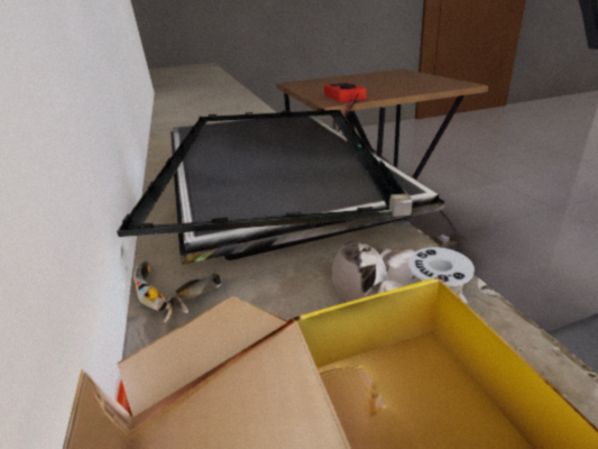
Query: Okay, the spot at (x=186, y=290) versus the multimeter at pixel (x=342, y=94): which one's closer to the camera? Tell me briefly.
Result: The spot at (x=186, y=290) sits closer.
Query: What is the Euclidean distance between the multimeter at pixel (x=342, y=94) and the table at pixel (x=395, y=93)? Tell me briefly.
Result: It's about 189 millimetres.
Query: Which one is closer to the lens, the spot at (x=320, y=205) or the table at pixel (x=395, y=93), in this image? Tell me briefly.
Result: The spot at (x=320, y=205).
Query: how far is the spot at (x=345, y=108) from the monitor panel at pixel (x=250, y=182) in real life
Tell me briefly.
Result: Roughly 647 millimetres.
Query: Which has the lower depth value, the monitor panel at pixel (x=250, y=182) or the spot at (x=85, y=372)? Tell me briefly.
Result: The spot at (x=85, y=372).
